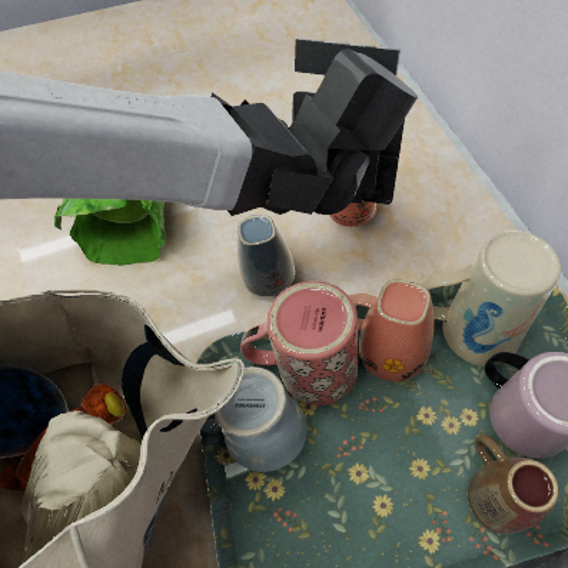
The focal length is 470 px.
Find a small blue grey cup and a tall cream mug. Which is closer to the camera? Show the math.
Small blue grey cup: pixel (261, 262), depth: about 54.3 cm
Tall cream mug: pixel (498, 304), depth: about 44.6 cm
Compare the depths: 44.6 < 54.3
Closer: tall cream mug
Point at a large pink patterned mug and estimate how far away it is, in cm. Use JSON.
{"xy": [305, 336], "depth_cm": 43.2}
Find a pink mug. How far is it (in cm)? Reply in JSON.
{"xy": [397, 318], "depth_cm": 45.6}
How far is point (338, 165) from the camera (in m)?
0.380
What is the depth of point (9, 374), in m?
0.473
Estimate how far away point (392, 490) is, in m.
0.480
